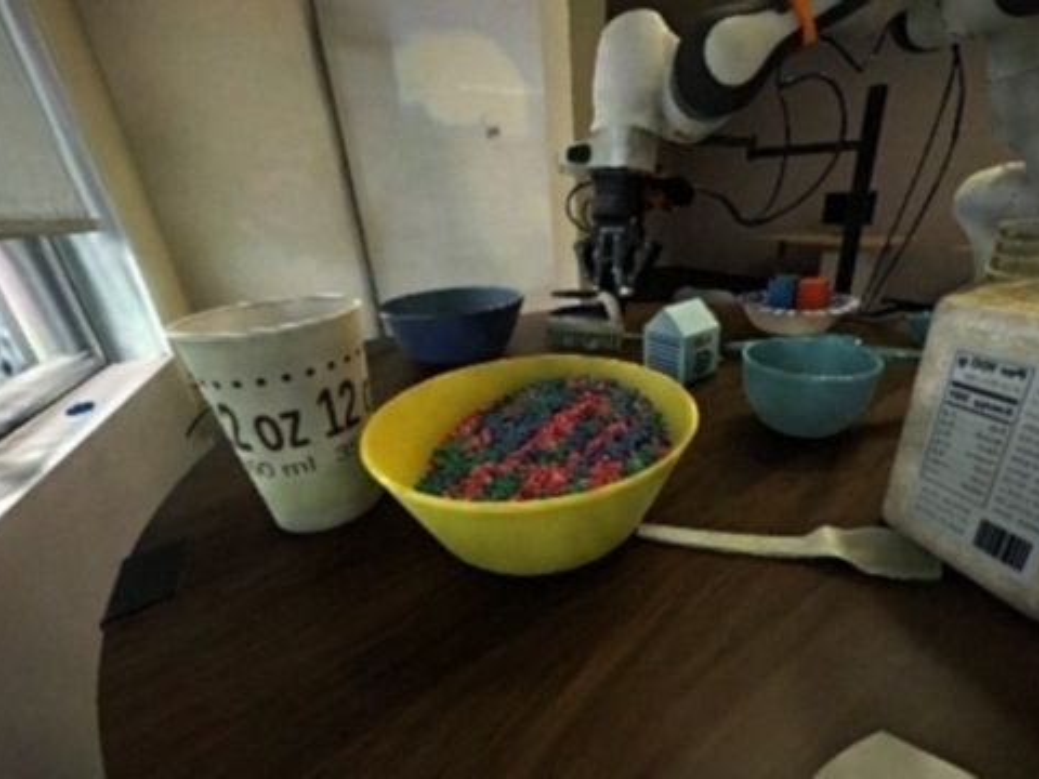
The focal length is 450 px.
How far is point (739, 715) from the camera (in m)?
0.157
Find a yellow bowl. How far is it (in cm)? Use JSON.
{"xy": [479, 533], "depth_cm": 18.5}
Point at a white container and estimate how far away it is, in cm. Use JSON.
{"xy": [293, 390], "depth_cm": 22.1}
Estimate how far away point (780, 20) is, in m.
0.468
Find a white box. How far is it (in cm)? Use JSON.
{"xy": [678, 336], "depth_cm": 40.1}
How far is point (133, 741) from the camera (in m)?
0.159
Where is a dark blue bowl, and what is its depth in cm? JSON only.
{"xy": [462, 323], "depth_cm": 47.6}
